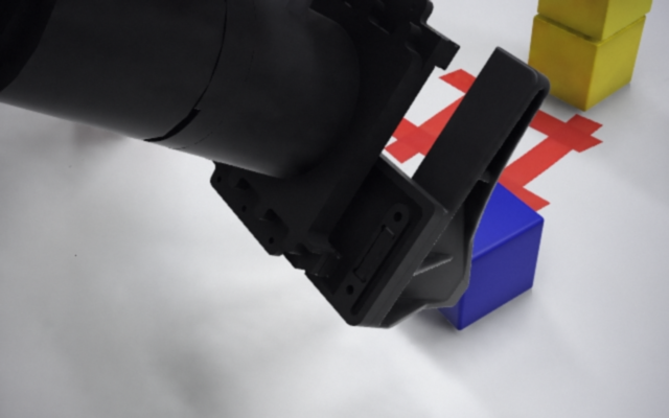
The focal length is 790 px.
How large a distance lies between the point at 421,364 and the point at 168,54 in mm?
221

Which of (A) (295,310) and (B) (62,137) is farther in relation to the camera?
(B) (62,137)

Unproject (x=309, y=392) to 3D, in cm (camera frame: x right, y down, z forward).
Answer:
(-1.1, 8.5, 36.6)

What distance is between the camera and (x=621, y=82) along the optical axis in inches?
20.24

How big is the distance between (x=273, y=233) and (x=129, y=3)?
0.352ft

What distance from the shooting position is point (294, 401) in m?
0.363

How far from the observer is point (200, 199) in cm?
46.7

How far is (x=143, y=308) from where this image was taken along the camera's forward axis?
40.9cm

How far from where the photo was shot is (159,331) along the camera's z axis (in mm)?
397

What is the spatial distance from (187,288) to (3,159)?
0.177 m

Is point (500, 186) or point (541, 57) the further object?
point (541, 57)

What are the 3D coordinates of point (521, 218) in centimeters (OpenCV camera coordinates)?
(8.7, 0.5, 36.9)

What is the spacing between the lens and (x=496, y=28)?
58.3cm

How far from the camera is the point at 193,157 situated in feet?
1.626

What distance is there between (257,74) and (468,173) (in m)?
0.073

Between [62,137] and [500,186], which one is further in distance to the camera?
[62,137]

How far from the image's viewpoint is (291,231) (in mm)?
263
